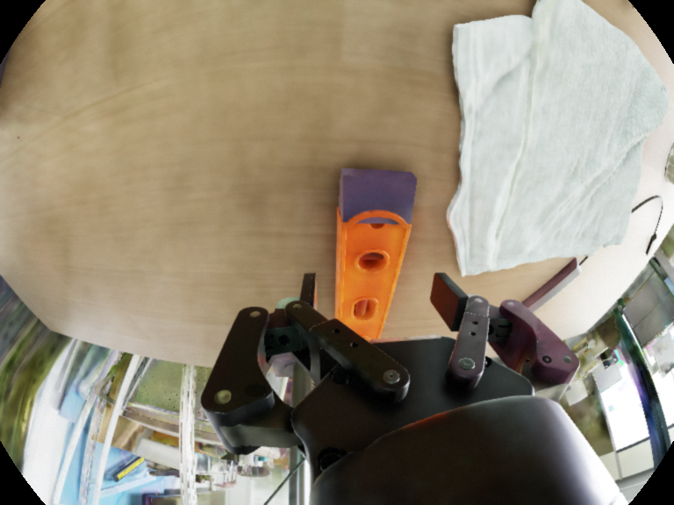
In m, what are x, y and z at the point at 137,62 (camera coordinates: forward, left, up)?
(0.089, 0.109, 0.104)

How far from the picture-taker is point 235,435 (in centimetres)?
6.3

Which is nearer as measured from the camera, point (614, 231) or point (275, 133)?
point (275, 133)

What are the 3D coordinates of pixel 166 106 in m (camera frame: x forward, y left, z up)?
(0.112, 0.095, 0.082)

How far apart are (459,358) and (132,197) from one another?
0.21 m

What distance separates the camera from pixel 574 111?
0.10m

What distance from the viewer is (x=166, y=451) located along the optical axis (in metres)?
0.77

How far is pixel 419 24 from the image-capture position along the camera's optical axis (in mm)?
91

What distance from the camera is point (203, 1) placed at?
0.07 metres

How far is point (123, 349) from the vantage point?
336mm

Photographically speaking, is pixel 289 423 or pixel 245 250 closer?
pixel 289 423

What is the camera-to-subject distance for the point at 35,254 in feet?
0.58

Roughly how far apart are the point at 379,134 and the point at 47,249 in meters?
0.36

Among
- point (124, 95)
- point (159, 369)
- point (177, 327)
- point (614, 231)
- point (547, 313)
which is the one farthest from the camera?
point (159, 369)

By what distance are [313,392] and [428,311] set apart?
21.0cm

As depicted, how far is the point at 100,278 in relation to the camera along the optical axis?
0.21 metres

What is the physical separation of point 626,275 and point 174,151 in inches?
24.23
